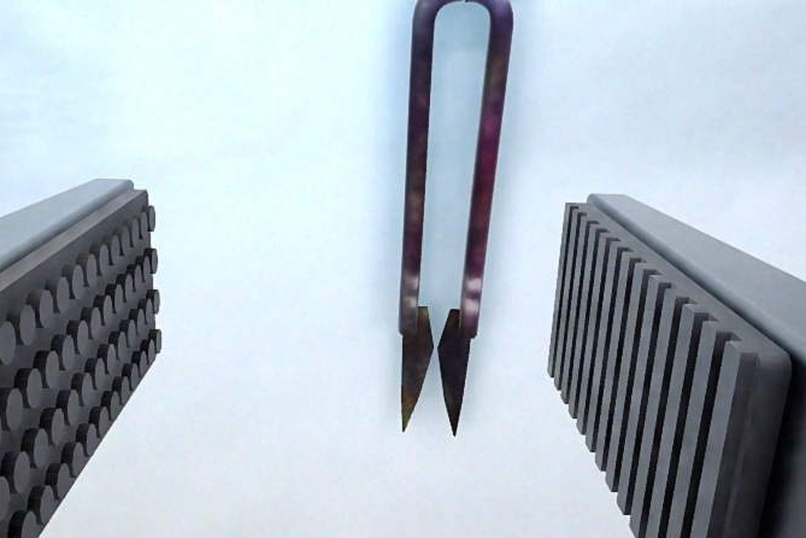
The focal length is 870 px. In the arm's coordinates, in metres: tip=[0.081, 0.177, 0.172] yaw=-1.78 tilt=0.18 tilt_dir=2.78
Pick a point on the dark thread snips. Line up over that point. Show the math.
Dark thread snips: pixel (422, 17)
Going straight down, the gripper lands at: (377, 79)
Error right in the image ≈ 0.010 m
Error up in the image ≈ 0.015 m
Image right, in the arm's axes = (cos(yaw), sin(yaw)) = (cos(-1.78), sin(-1.78)) = (-0.208, -0.978)
Image up, in the arm's axes = (-sin(yaw), cos(yaw)) = (0.978, -0.208)
Move = error right · image right + error up · image up = 0.010 · (-0.208, -0.978) + 0.015 · (0.978, -0.208) = (0.013, -0.013) m
Goal = tip + move = (0.081, 0.177) + (0.013, -0.013) = (0.094, 0.164) m
Length of the move = √(0.013² + (-0.013)²) = 0.018 m
Lined up already (within 0.02 m)? 0.018 < 0.02, so yes
